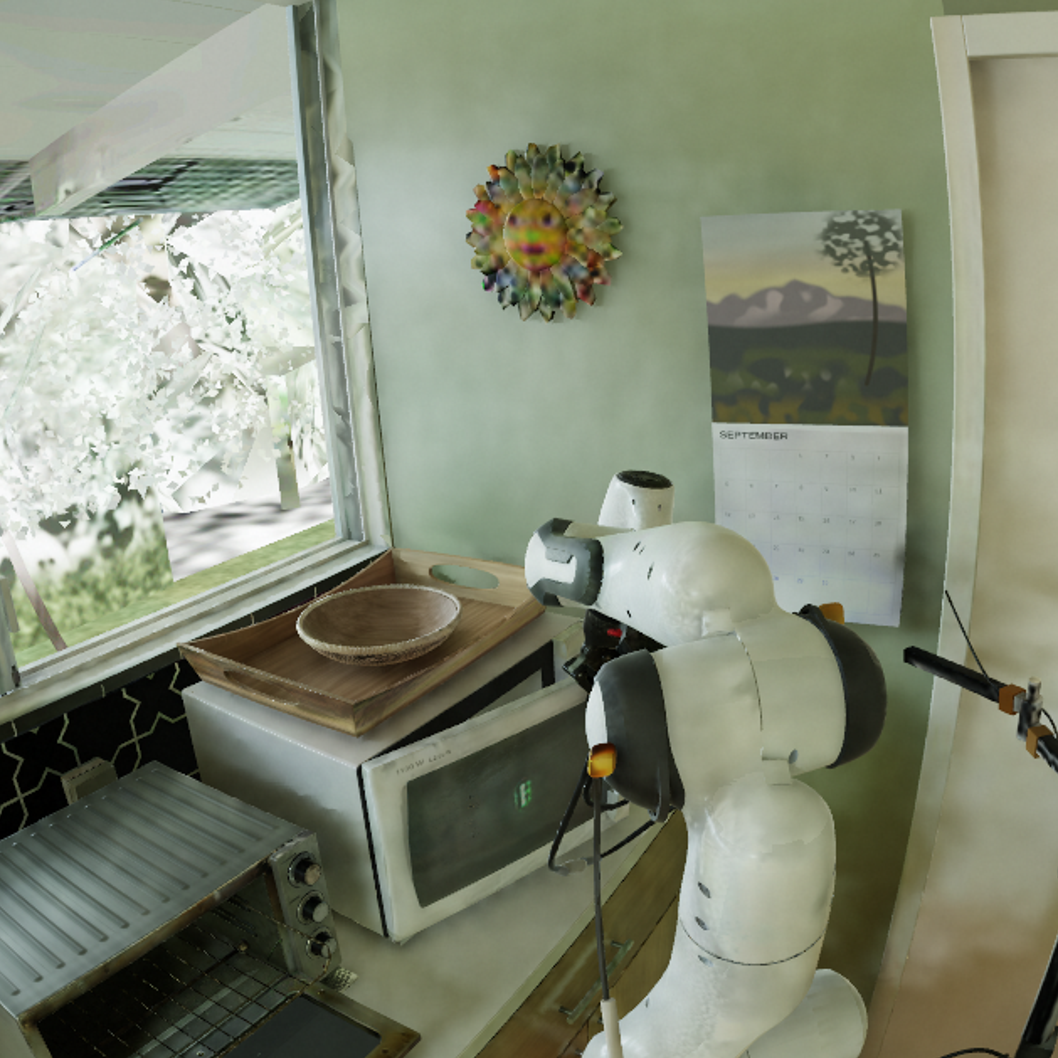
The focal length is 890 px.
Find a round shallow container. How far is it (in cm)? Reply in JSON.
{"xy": [387, 629], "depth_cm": 137.3}
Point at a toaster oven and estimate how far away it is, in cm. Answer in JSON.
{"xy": [69, 966], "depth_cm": 71.7}
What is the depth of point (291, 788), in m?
1.11
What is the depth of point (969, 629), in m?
1.13
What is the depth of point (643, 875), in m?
1.28
